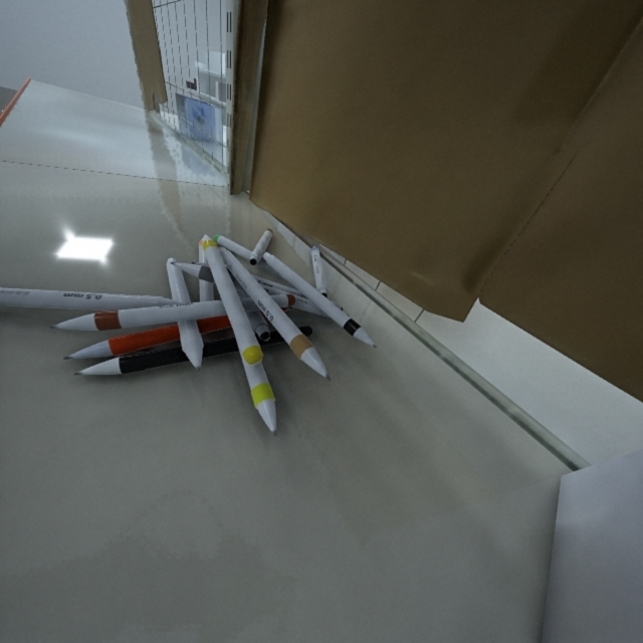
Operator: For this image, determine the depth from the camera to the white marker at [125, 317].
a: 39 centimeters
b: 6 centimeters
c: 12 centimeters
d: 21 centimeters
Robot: c
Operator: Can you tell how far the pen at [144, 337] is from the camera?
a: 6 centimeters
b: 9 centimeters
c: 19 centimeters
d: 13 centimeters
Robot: d
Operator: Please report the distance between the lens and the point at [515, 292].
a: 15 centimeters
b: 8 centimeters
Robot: a
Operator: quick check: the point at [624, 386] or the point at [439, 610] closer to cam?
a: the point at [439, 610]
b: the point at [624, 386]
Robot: a
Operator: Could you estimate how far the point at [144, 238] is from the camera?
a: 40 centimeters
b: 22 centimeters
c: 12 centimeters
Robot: b
